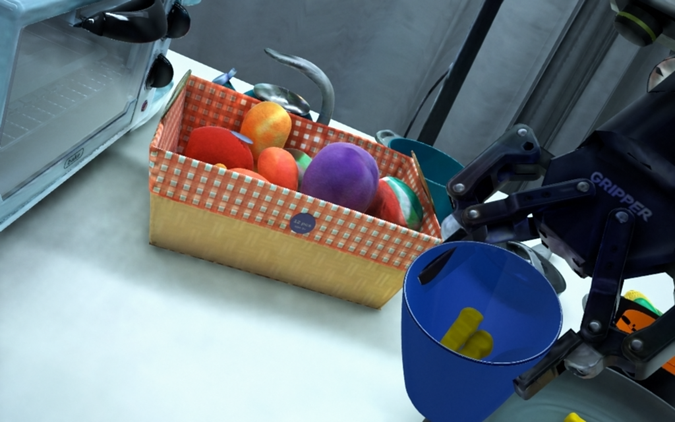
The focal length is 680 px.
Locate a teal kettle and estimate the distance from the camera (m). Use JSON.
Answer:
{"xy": [324, 117], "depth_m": 0.791}

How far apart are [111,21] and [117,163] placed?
9.55 inches

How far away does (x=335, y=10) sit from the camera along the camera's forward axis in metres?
1.442

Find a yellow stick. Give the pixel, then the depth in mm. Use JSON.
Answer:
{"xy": [460, 327], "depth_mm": 370}

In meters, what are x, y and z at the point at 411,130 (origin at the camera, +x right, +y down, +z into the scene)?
(0.164, -0.179, 1.505)

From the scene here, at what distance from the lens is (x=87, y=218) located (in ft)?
1.896

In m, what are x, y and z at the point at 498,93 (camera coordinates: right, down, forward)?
(0.322, -0.236, 1.364)

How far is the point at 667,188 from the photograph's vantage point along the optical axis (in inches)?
12.98

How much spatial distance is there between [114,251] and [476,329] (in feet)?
1.046

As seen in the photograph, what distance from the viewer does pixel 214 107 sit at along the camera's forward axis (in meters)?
0.680

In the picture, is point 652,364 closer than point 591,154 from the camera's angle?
Yes

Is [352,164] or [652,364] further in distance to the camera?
[352,164]

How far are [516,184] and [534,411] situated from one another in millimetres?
1033

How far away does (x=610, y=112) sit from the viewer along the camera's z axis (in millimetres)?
1454

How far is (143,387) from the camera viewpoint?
1.470ft

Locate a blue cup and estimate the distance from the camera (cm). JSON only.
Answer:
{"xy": [507, 302], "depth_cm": 36.9}

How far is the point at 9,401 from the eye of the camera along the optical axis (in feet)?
1.309

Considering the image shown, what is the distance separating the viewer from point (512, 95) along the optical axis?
4.432 ft

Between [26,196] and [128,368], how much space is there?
149 millimetres

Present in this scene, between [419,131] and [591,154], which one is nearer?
[591,154]
